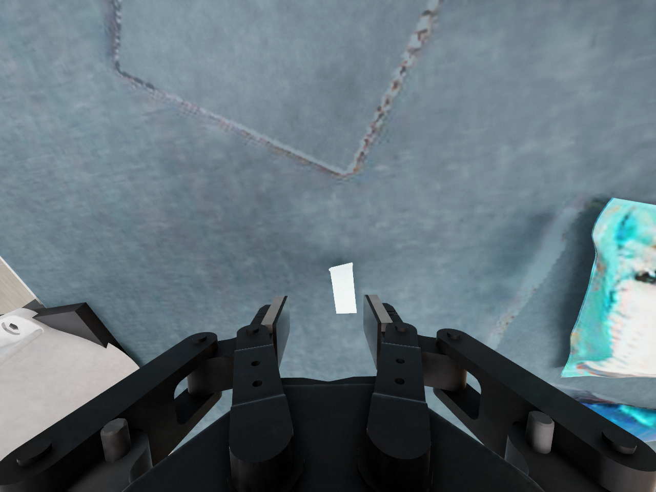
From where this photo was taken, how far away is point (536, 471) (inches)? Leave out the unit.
2.4
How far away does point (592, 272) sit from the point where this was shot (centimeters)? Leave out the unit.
19.8
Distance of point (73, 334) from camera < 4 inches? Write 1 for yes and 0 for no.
0
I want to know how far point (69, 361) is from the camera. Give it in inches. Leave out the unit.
9.9
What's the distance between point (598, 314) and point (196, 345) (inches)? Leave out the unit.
11.1
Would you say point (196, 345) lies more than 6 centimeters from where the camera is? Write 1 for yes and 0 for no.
1
